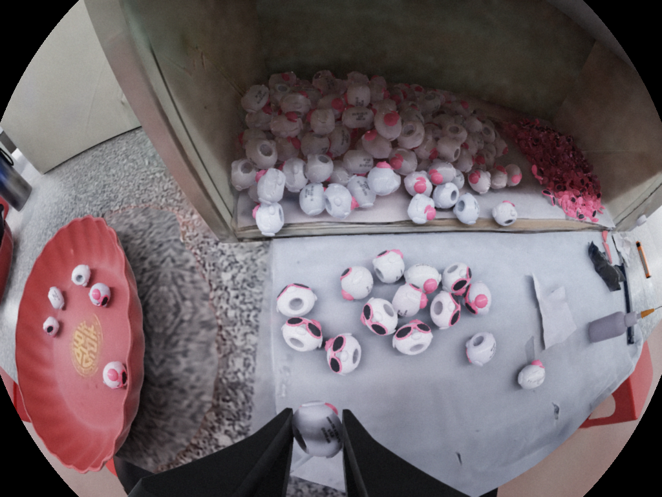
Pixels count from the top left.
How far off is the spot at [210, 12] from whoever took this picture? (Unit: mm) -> Relative to the camera, the spot at [210, 12] sits at a depth of 97 mm.
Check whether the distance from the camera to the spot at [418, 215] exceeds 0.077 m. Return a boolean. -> true
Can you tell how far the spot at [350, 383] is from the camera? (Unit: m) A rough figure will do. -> In this image, the depth of the spot at [350, 383] is roughly 0.15 m.
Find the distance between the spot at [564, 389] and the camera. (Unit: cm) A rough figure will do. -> The range from the camera to the spot at [564, 389] is 13 cm.
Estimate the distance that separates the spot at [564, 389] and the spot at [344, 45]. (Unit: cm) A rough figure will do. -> The actual distance between the spot at [564, 389] and the spot at [344, 45] is close to 48 cm.
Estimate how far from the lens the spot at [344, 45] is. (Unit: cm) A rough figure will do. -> The range from the camera to the spot at [344, 45] is 25 cm.
